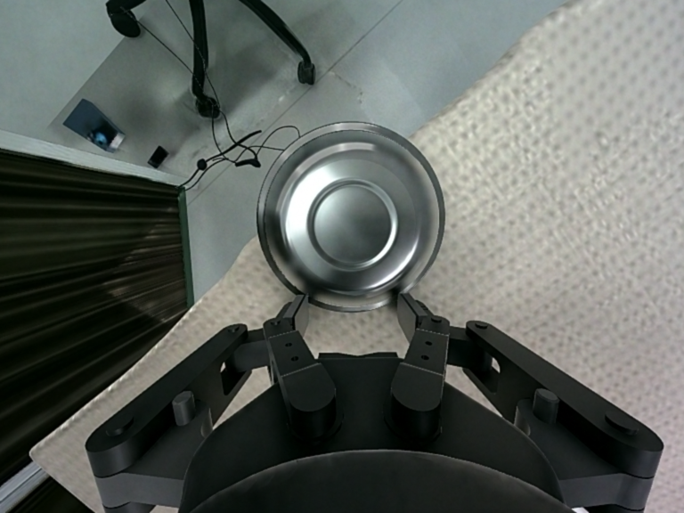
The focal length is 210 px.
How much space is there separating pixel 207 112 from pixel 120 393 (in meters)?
0.913

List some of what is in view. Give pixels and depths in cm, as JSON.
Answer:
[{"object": "office chair", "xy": [304, 71], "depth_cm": 73.7}, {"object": "steel bowl", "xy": [386, 222], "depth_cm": 10.1}]

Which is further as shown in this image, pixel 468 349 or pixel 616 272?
pixel 616 272

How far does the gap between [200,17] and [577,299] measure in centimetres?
110.1

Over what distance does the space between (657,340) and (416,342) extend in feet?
0.737

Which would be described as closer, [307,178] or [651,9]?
[307,178]

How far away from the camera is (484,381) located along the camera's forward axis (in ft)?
0.300

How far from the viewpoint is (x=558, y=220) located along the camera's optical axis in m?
0.145

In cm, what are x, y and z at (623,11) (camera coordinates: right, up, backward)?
(16.5, 14.3, -12.4)

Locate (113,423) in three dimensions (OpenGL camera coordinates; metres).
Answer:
(-0.058, -0.042, -0.054)

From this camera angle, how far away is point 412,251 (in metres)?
0.103

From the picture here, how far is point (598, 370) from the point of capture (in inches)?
6.43

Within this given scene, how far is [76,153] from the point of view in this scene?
1.538ft

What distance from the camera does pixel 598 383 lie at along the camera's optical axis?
0.165 m

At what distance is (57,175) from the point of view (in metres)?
0.450

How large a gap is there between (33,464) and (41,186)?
1.812 feet

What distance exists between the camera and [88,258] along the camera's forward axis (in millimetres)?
510

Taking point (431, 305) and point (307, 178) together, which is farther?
point (431, 305)
